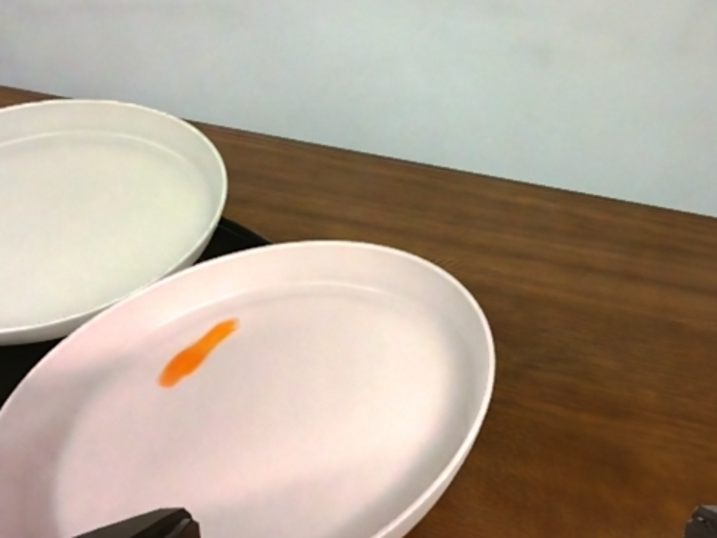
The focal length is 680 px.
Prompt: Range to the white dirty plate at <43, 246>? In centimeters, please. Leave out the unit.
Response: 36.9

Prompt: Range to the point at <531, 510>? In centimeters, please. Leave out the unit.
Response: 25.6

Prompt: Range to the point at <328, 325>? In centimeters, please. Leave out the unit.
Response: 30.3

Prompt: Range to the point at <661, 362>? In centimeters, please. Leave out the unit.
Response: 33.1

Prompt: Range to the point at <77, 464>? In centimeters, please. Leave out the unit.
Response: 26.2

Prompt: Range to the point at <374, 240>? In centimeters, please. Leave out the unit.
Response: 42.2

